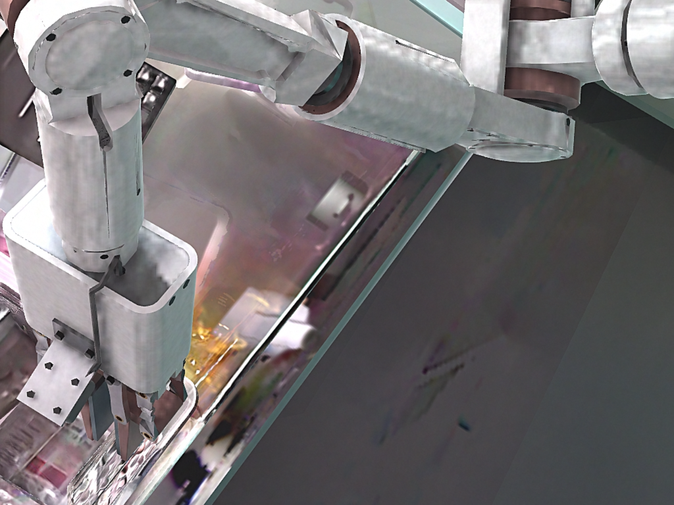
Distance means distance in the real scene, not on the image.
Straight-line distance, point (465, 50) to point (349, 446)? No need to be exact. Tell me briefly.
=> Roughly 1.0 m in a straight line.
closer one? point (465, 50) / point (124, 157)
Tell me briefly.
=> Point (124, 157), by the look of it.
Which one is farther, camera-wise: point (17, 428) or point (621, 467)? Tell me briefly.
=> Probably point (621, 467).
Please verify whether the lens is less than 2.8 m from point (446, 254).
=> yes
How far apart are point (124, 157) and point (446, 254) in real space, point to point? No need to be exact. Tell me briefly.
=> Roughly 1.4 m in a straight line.
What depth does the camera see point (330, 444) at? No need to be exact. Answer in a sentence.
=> I'd say 1.6 m.
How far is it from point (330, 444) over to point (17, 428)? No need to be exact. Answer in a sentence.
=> I get 0.9 m.
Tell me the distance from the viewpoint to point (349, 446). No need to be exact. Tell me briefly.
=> About 1.6 m from the camera.
